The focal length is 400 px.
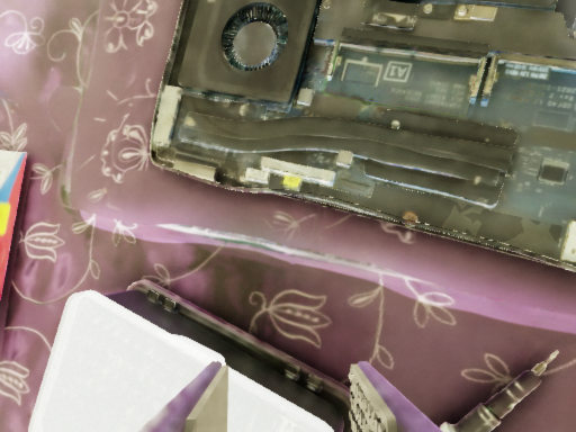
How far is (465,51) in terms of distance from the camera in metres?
0.189

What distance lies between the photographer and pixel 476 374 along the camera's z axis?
0.642 ft

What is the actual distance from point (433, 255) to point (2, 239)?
11.65 inches

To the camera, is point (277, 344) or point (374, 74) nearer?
point (374, 74)

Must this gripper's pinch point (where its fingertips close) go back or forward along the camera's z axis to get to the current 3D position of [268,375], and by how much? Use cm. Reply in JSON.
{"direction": "forward", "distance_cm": 7.6}

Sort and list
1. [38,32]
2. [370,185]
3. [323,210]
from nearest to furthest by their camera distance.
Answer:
[370,185] → [323,210] → [38,32]

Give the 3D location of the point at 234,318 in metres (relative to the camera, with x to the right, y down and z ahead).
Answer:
(-0.032, 0.062, 0.238)

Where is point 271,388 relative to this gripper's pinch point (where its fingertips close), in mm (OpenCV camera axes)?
(-8, 23, 64)

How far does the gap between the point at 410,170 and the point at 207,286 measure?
0.451ft

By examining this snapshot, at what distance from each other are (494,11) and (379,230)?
116 mm

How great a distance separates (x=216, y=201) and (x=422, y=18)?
0.492 ft

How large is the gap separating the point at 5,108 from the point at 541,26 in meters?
0.354

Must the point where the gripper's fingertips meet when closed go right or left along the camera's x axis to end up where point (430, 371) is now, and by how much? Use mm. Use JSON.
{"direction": "right", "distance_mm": 72}

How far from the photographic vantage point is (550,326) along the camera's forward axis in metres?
0.186

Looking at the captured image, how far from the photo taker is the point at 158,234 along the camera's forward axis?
256 mm

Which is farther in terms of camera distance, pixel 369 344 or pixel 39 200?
pixel 39 200

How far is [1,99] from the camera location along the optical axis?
0.306 meters

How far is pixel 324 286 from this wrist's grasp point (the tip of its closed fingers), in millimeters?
94

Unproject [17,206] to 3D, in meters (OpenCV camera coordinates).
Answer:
(-0.198, -0.007, 0.290)

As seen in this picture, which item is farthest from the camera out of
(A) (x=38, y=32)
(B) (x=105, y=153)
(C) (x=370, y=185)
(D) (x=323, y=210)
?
(A) (x=38, y=32)

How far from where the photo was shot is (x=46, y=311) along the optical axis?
281 millimetres

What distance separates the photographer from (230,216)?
0.792ft

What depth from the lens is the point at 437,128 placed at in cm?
19.0

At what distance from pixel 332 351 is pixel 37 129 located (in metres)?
0.262

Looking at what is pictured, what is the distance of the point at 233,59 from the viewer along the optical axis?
228mm

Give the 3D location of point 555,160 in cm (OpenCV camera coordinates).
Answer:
(11.9, -2.5, 17.6)
